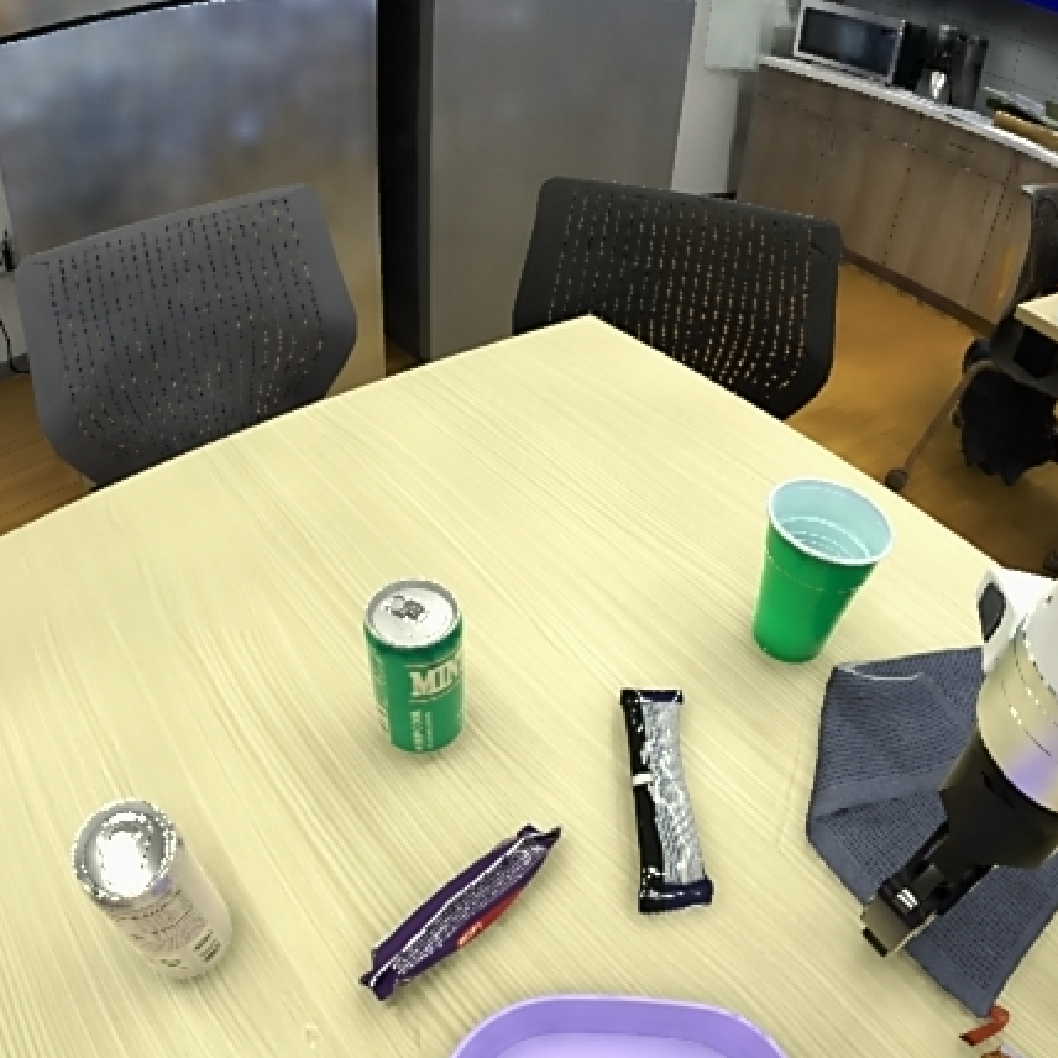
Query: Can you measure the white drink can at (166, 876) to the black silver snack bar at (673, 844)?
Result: 10.8 inches
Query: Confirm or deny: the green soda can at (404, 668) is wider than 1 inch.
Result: Yep
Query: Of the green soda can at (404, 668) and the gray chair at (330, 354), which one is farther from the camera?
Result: The gray chair
